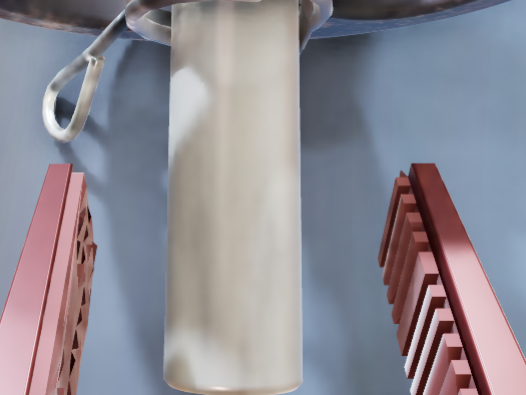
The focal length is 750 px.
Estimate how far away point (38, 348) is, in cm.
9.7
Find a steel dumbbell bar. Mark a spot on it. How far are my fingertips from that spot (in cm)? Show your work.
Where the fingertips would meet: at (240, 214), depth ≈ 13.0 cm
Steel dumbbell bar: at (245, 135), depth ≈ 14.1 cm
Ahead = object depth − fingertip depth = 14.1 − 13.0 = 1.1 cm
Right of the fingertips ≈ 0.2 cm
Down from the fingertips ≈ -1.3 cm
Straight-line distance = √(ahead² + right² + down²) = √(1.1² + 0.2² + (-1.3)²) = 1.7 cm
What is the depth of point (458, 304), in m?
0.102
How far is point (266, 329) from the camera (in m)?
0.135
